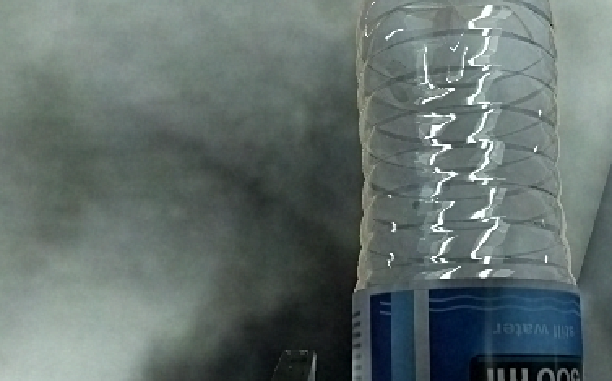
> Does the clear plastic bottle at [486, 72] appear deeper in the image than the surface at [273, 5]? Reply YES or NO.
NO
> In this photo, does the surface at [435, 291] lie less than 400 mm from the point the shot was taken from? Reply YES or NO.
YES
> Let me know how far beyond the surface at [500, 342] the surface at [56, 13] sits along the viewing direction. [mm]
29 mm
